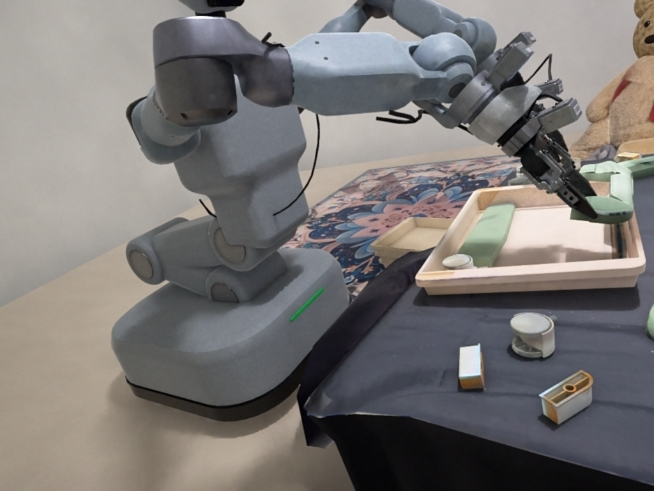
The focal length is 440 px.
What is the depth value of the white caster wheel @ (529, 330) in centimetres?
roughly 50.2 centimeters
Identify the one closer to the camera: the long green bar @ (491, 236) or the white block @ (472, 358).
the white block
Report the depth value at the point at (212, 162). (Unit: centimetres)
roughly 90.5 centimeters
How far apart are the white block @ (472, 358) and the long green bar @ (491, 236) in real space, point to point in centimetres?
roughly 33.9 centimeters
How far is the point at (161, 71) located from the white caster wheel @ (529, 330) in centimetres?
roughly 51.1 centimeters
